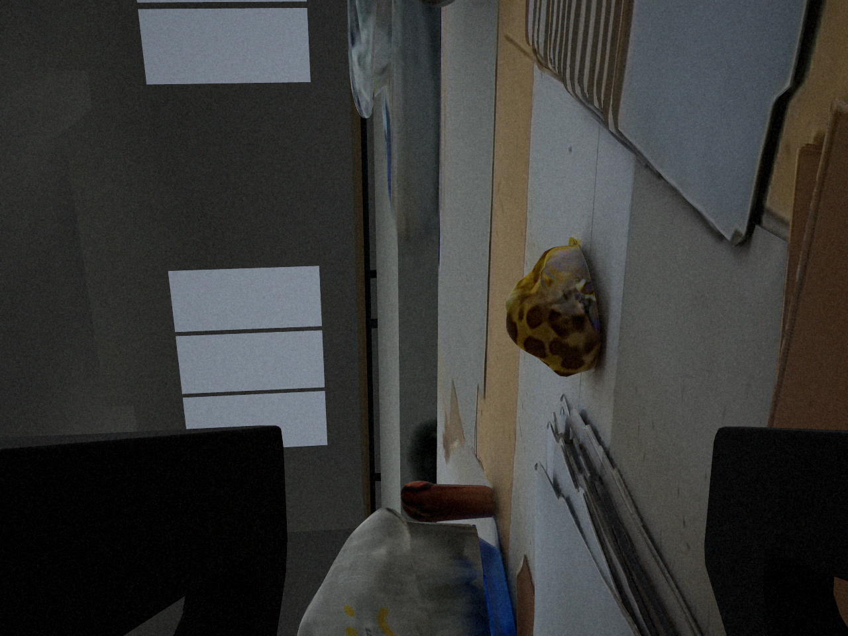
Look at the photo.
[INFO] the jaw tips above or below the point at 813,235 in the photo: Below
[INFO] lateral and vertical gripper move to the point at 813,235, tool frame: Right by 13.4 centimetres; down by 1.9 centimetres
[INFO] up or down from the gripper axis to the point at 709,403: Down
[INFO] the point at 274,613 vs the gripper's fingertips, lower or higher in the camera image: Lower
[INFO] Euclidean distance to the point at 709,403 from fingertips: 37.9 centimetres
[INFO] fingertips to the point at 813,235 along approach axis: 24.5 centimetres
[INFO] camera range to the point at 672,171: 46.4 centimetres
